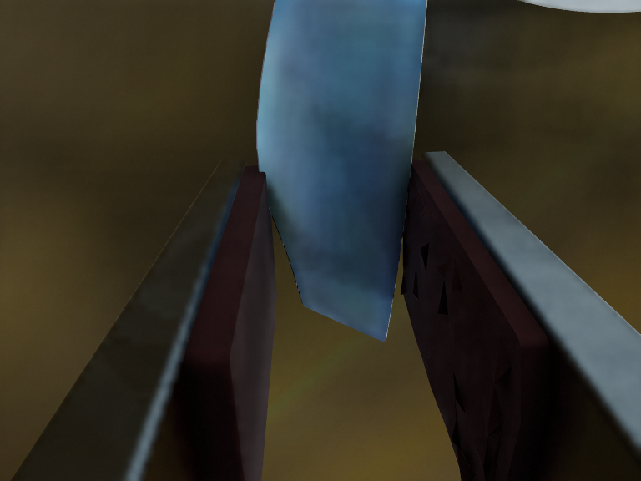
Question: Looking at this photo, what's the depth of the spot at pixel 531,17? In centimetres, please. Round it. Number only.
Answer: 13

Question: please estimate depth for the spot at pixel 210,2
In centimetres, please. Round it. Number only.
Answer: 13

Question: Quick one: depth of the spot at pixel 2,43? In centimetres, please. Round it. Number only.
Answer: 13

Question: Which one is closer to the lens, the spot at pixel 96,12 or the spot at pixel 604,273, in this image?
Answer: spot at pixel 96,12

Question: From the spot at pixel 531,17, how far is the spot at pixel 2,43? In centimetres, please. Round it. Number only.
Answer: 13

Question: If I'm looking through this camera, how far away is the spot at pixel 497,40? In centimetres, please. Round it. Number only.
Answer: 14

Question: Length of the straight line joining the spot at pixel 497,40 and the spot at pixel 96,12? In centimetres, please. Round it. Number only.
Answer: 10

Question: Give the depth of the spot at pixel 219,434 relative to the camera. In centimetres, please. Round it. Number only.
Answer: 4

